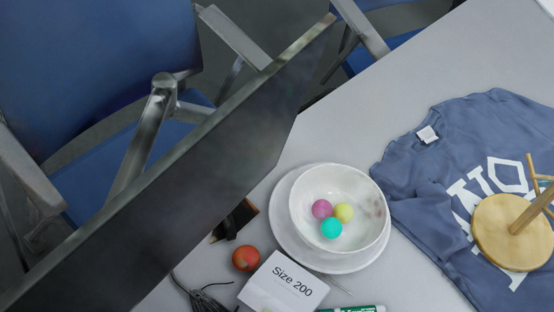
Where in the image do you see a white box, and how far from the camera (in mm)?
(295,298), 1175 mm

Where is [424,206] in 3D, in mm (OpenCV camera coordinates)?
(278, 96, 1314)

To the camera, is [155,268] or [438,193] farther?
[438,193]

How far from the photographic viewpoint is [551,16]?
1.677 metres

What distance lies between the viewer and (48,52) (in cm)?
141.9

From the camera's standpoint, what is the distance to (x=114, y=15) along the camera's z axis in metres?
1.488

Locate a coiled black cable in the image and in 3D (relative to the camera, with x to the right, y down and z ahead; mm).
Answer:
(205,304), at (-120, 249, 1171)

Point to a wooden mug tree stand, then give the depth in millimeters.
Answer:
(520, 236), 1321 millimeters

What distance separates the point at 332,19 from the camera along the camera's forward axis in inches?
33.17

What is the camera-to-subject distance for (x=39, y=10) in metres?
1.362

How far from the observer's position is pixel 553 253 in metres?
1.326

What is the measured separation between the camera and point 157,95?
3.419 ft

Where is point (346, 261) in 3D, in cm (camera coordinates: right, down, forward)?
(12.5, 18.9, 124.9)

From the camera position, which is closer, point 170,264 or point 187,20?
point 170,264

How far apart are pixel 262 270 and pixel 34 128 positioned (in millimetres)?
610

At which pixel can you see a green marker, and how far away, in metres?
(371,311), 1.198 metres

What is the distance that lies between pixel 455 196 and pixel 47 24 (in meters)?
0.873

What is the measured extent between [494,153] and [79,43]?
890mm

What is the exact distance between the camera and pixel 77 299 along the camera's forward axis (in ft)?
2.446

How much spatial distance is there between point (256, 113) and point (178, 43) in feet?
2.769

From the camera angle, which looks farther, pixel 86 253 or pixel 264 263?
pixel 264 263
